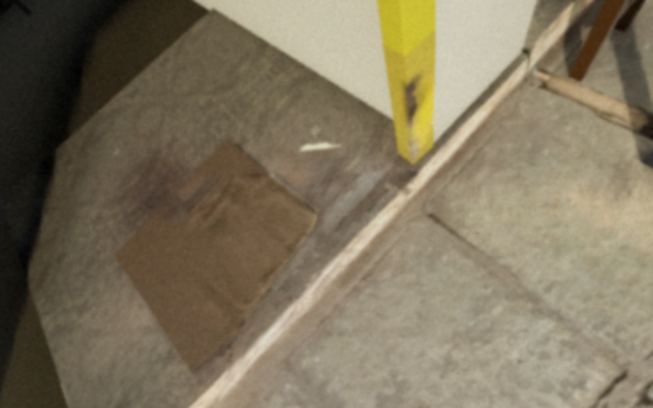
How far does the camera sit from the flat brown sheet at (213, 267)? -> Depth: 1.173m.
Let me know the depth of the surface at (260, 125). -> 1.374m from the camera.
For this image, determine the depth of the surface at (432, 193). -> Maybe 1.180m.
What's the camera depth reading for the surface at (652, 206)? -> It's roughly 1.007m from the lens.
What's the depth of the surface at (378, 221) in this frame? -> 1.125m.
